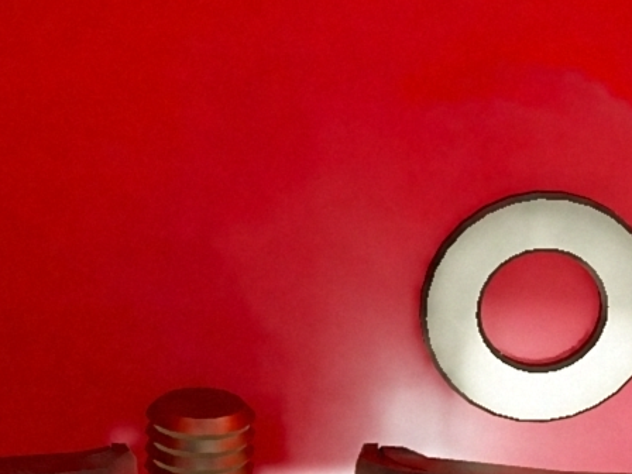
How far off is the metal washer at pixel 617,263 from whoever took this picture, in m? 0.115 metres or so.
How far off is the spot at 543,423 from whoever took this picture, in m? 0.119 metres or so.
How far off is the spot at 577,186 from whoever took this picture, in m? 0.115 metres or so.
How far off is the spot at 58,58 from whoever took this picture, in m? 0.110 metres or so.
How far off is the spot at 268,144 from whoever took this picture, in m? 0.112 metres or so.
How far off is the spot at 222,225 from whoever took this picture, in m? 0.114 metres or so.
